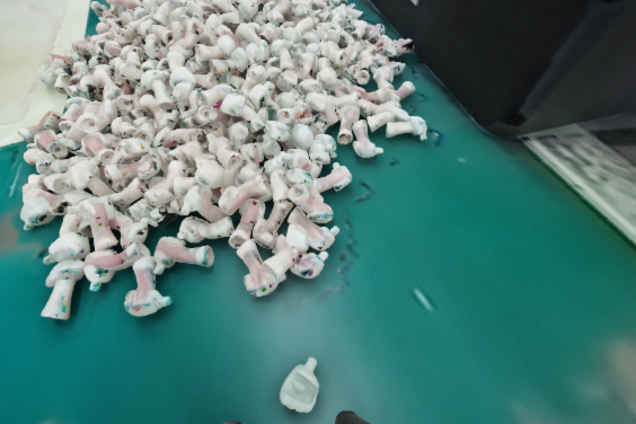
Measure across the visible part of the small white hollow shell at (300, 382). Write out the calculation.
Real size ≈ 1.2 cm
Edges: (285, 379), (319, 387)
Size in pixels = √((319 − 285)² + (387 − 379)²) = 35 px
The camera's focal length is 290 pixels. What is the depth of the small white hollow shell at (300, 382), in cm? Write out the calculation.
Distance from the camera = focal length × real size ÷ size in pixels = 290 × 1.2 ÷ 35 = 9.9 cm
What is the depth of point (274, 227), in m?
0.124
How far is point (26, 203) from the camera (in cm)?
13.0
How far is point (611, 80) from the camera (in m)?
0.141
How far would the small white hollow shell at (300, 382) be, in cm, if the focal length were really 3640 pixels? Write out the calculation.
Distance from the camera = focal length × real size ÷ size in pixels = 3640 × 1.2 ÷ 35 = 124.8 cm
